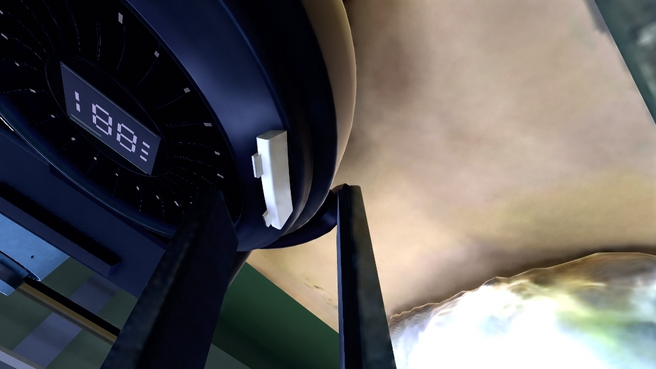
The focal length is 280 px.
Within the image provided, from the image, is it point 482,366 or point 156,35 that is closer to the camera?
point 156,35

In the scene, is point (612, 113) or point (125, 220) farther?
point (125, 220)

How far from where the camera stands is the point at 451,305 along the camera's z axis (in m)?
0.225

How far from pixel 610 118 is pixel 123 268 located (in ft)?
1.034

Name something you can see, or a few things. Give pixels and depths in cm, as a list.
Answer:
- white strip (273, 152): 8.2 cm

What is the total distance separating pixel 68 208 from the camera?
7.85 inches

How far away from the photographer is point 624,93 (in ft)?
0.408

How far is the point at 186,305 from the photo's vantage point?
0.226ft

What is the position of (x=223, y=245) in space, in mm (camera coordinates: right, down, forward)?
(-35, 20, 94)

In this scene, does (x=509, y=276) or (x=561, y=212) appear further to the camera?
(x=509, y=276)

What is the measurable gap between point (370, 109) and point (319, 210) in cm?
6.9

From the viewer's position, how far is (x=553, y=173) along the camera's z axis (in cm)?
15.8

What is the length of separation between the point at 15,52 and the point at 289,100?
5.31 inches

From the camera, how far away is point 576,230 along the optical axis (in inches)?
6.94

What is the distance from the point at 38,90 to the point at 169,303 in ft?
0.443

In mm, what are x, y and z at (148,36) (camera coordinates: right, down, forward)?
(-61, -51, 97)

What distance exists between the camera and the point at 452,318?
0.204m

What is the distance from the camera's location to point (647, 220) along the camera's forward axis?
15.6cm
